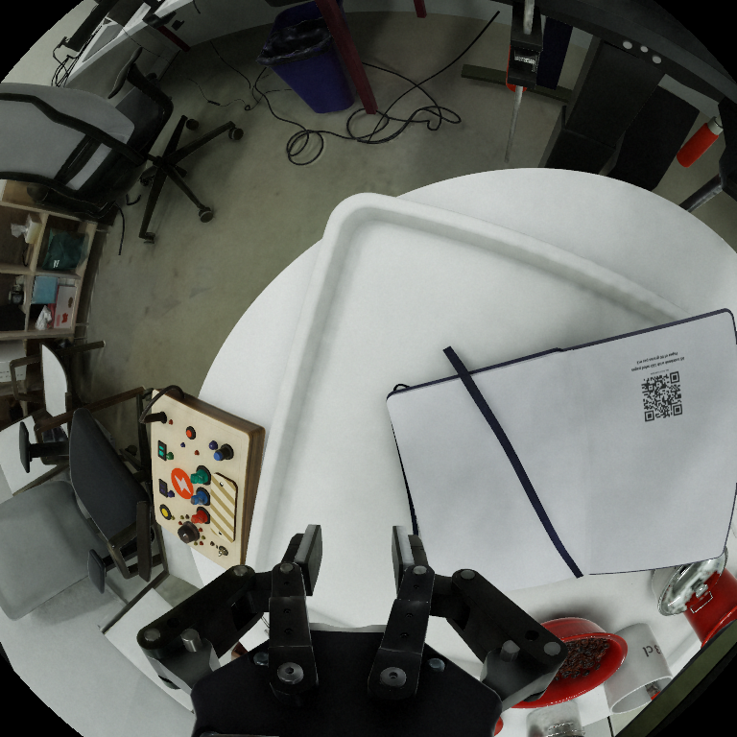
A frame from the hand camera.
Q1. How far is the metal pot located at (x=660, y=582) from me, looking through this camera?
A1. 17.6 cm

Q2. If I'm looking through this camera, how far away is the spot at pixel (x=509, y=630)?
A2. 7.0 cm

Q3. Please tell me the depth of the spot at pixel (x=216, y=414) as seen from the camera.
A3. 29.9 cm

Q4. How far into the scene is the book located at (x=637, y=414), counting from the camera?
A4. 17.3 cm

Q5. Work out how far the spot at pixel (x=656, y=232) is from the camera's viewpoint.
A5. 18.9 cm

